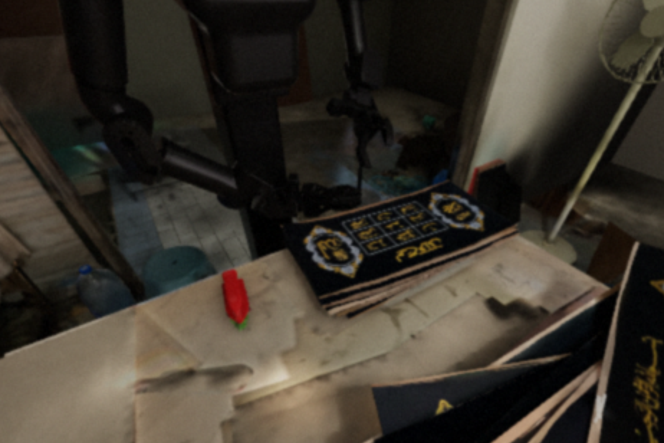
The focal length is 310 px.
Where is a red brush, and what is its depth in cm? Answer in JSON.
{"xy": [239, 309], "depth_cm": 58.6}
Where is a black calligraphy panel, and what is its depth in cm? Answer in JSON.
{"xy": [459, 216], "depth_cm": 84.5}
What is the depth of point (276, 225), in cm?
108.5
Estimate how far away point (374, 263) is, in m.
0.71
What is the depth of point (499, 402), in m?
0.38
